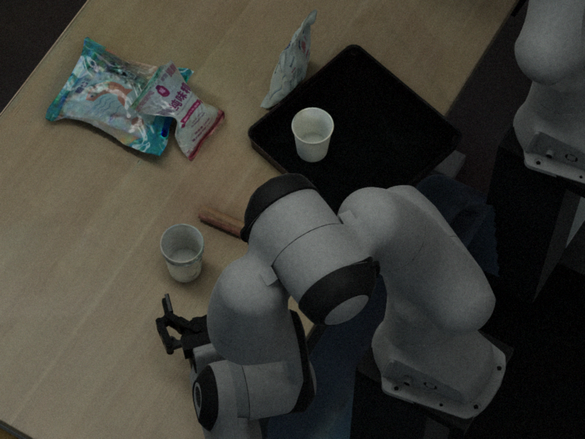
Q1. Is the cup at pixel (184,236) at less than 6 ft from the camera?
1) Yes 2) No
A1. 2

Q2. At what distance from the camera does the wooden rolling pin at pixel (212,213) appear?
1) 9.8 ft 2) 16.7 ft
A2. 1

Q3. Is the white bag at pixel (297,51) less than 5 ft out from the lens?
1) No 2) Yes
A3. 1

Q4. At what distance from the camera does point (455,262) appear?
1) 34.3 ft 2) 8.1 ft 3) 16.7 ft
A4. 2

